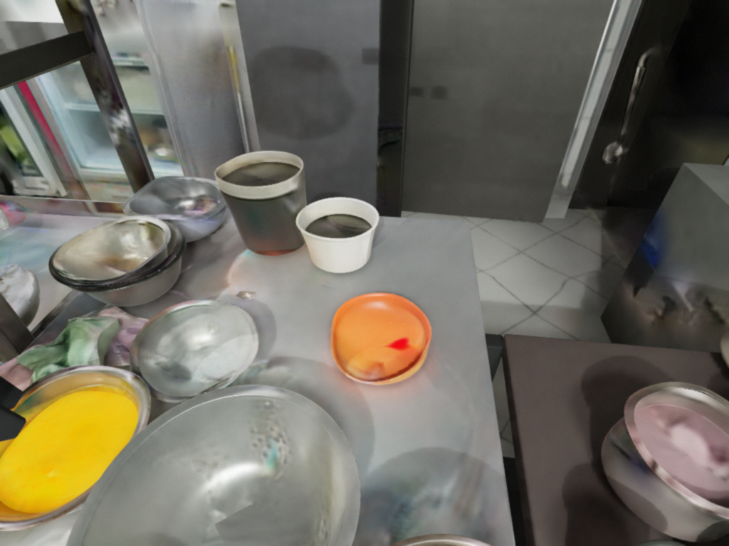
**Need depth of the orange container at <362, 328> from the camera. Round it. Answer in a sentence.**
The orange container at <362, 328> lies at roughly 62 cm from the camera.

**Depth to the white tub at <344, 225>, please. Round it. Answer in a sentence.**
The depth of the white tub at <344, 225> is 74 cm.

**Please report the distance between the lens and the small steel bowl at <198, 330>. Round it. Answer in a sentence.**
Seen from the camera, the small steel bowl at <198, 330> lies at a depth of 58 cm.

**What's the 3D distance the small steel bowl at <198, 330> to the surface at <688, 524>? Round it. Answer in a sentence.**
A string stretched from the small steel bowl at <198, 330> to the surface at <688, 524> would measure 65 cm.

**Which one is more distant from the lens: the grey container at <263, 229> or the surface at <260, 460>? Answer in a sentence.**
Between the surface at <260, 460> and the grey container at <263, 229>, the one that lies farther from the camera is the grey container at <263, 229>.

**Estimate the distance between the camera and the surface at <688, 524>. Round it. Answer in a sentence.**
The surface at <688, 524> lies at roughly 46 cm from the camera.

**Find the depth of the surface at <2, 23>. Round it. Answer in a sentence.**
The depth of the surface at <2, 23> is 69 cm.

